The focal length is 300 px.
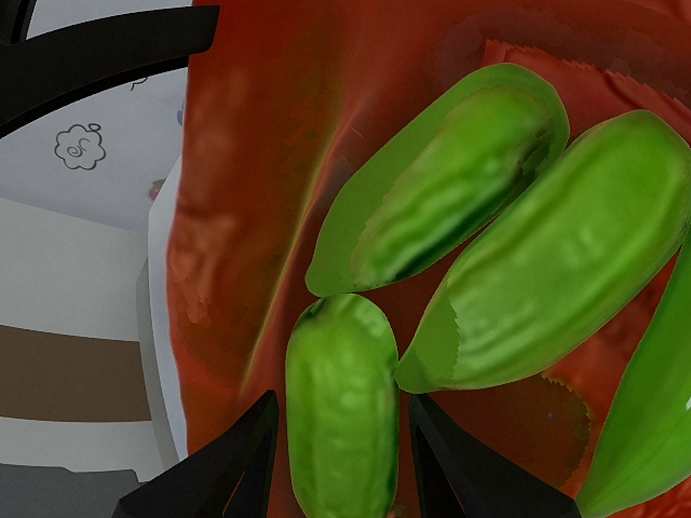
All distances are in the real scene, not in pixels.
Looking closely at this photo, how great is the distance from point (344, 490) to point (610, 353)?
106 millimetres

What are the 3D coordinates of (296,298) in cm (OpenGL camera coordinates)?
(-2.5, -2.0, -15.2)

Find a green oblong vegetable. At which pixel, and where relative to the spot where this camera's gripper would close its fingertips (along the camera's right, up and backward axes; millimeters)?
[505, 104], offset (48, 101, 38)

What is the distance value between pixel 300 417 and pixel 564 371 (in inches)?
3.85

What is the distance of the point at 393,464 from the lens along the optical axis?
9.4 centimetres

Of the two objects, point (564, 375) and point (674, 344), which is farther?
point (564, 375)

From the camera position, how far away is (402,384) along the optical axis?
9.7 cm

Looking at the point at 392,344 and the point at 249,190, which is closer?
the point at 249,190

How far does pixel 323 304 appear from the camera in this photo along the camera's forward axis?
0.372 ft

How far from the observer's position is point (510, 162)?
0.08m

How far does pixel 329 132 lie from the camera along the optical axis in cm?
6.8

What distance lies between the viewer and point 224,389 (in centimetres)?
7.8

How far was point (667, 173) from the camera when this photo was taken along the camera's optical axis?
0.134 ft

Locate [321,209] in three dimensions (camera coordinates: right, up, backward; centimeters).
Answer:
(-1.2, 2.3, -14.4)

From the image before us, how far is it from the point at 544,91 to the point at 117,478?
625mm

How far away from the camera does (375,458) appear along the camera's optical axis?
0.09 m

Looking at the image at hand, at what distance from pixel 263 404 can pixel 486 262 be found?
3.33 inches
